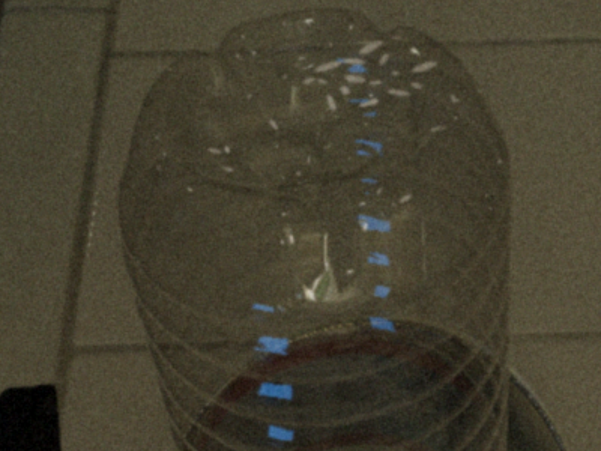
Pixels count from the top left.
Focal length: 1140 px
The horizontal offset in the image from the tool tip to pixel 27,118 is 12.7 cm to the left.
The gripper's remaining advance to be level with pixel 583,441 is 16.1 cm.
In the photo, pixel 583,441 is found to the right of the gripper.
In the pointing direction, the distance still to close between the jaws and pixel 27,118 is 23.7 cm.
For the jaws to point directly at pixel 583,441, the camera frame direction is down.
